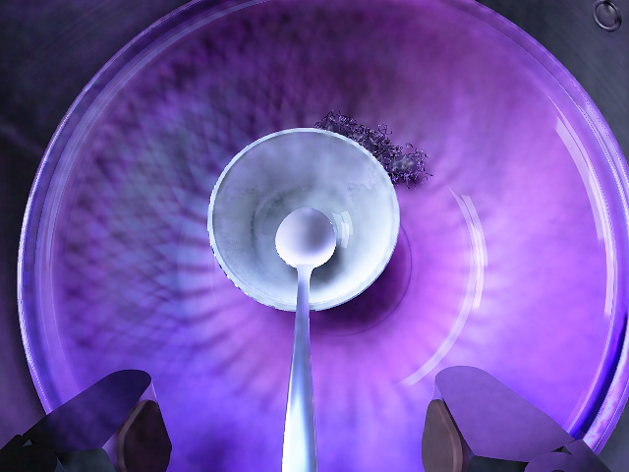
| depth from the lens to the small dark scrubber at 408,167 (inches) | 8 |
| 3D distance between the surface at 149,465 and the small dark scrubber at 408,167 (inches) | 9 |
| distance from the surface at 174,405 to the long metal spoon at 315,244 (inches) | 5 |
